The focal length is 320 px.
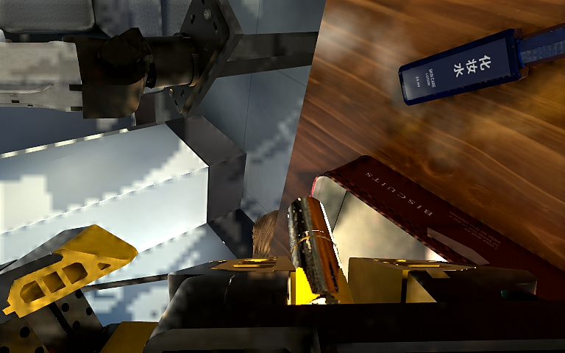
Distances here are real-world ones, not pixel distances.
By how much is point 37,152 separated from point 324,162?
5.663 feet

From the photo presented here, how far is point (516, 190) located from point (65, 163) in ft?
5.775

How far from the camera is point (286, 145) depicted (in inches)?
60.14

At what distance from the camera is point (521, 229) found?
0.210 metres

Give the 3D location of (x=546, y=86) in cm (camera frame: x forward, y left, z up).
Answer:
(17.8, -15.0, 5.1)

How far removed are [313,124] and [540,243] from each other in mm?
204

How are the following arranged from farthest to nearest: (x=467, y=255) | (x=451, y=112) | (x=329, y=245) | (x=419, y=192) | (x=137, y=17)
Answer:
1. (x=137, y=17)
2. (x=419, y=192)
3. (x=451, y=112)
4. (x=467, y=255)
5. (x=329, y=245)

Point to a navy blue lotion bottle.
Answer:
(496, 64)

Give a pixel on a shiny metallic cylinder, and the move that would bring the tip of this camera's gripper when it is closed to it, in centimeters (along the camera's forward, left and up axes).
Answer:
[314,216], offset (2.6, -0.1, 2.1)

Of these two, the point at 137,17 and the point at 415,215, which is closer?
the point at 415,215

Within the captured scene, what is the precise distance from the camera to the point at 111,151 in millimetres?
1636

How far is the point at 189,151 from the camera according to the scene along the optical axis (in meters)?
1.747

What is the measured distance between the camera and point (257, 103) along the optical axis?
5.228 feet

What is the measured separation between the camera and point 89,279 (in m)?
0.181

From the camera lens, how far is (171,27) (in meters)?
1.544

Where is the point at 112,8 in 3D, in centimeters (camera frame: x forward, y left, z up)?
(152.9, 82.3, 81.6)

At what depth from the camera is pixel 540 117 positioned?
18.5 centimetres

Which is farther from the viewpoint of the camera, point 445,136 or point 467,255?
point 445,136

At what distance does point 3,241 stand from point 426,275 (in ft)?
5.112
